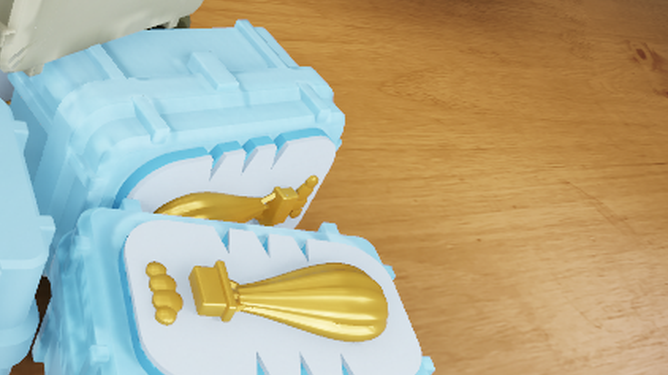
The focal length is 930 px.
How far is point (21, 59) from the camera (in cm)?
23.5
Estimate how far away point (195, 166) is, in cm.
25.7
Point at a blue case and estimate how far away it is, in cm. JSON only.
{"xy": [181, 306], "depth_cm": 22.1}
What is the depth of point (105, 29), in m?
0.259
